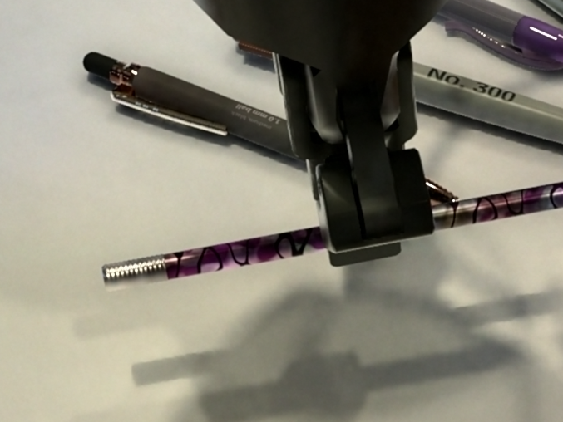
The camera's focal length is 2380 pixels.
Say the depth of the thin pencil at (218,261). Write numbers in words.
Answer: Seventy-one centimetres
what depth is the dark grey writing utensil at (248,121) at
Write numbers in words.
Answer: Seventy-eight centimetres
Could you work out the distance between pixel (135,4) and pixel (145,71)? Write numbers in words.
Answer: Four centimetres
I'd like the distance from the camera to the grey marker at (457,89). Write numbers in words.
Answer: Seventy-eight centimetres
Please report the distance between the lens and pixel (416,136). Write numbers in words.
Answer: Seventy-eight centimetres
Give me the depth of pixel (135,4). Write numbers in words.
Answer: Eighty-three centimetres
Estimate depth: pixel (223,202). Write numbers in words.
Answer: Seventy-seven centimetres
